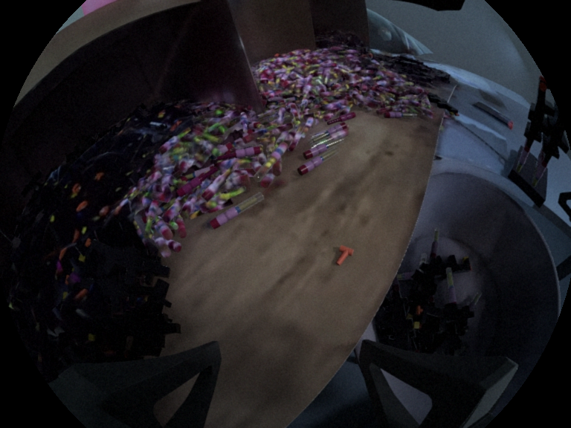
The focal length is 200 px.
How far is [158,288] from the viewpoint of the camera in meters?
0.160

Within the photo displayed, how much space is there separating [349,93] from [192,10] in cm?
37.2

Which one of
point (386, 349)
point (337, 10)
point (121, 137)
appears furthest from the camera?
point (337, 10)

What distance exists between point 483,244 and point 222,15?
605mm

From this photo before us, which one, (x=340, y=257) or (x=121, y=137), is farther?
(x=121, y=137)

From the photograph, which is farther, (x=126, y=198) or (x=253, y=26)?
(x=253, y=26)

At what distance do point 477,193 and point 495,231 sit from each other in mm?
78

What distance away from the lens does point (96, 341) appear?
10.8 centimetres

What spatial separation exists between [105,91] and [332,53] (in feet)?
2.505

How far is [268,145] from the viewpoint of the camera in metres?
0.260

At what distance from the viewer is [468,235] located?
0.253 meters

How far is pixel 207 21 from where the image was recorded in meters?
0.232

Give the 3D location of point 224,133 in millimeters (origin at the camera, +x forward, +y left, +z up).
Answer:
(267, 89, 117)

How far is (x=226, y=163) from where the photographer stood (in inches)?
9.19

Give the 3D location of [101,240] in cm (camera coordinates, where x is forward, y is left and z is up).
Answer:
(15.8, 20.7, -3.0)

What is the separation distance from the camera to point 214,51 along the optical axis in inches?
11.33

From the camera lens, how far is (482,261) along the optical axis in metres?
0.231
